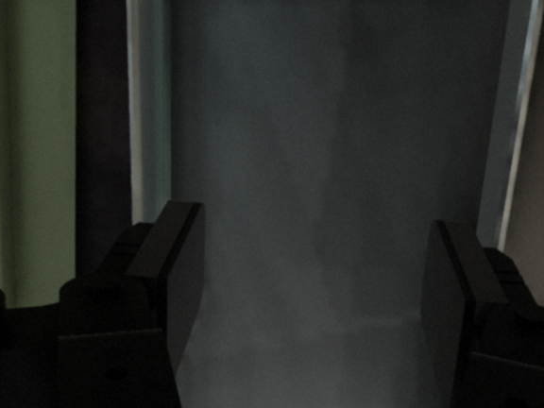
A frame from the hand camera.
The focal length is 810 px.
How far does the camera sit from pixel [314, 259]? -> roughly 9 in
How far does the camera sit from pixel [290, 382]? -> roughly 10 in
How far does the camera sit from pixel [368, 42]? -> roughly 8 in
How far does the camera sit from pixel [284, 4]? -> roughly 8 in
